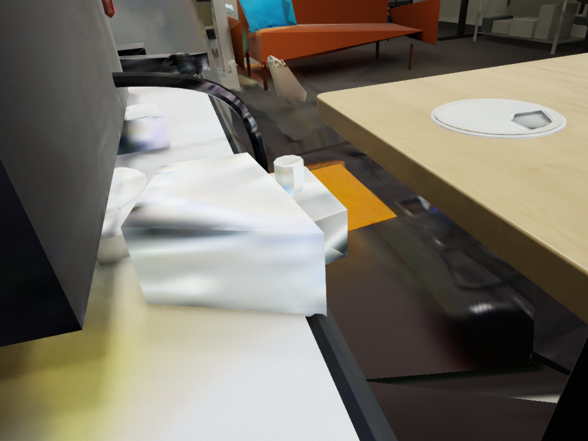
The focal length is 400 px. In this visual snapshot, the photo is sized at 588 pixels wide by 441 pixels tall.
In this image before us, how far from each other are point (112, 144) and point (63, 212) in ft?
0.213

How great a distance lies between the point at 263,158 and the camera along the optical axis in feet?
0.650

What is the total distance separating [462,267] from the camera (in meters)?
1.364

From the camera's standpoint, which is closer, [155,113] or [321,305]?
[321,305]

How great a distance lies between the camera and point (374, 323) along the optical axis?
1176 mm

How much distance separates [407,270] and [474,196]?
3.972 feet

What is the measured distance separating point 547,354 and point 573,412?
1.637 feet

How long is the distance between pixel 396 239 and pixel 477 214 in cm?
135.3

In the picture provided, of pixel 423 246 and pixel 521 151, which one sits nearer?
pixel 521 151

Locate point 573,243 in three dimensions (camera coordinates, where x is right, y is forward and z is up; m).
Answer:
(0.118, 0.170, -0.010)

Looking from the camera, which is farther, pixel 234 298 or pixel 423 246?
pixel 423 246

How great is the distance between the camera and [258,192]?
3.62 inches

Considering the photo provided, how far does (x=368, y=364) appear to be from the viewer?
1.054 metres

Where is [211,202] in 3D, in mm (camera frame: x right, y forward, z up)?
(-18, 89, 4)

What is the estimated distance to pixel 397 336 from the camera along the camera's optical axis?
3.703 ft

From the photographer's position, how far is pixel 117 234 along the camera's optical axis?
107mm

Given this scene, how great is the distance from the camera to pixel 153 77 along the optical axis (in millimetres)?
159
